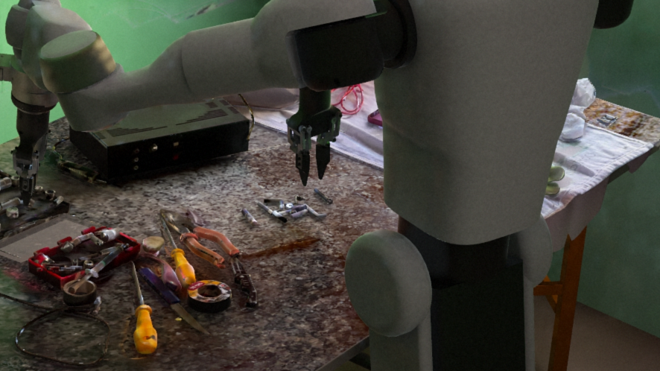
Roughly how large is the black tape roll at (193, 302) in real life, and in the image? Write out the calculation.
Real span ≈ 6.3 cm
Edge pixels: (187, 296), (230, 296)
Apparent span = 230 − 187 = 43 px
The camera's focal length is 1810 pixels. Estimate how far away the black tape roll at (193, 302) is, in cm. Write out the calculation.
Depth = focal length × real span ÷ apparent span = 1810 × 6.3 ÷ 43 = 265.2 cm
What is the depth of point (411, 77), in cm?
223.4
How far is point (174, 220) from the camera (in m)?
2.836
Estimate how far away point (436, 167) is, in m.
2.300
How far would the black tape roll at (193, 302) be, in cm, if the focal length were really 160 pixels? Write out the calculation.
Depth = focal length × real span ÷ apparent span = 160 × 6.3 ÷ 43 = 23.4 cm
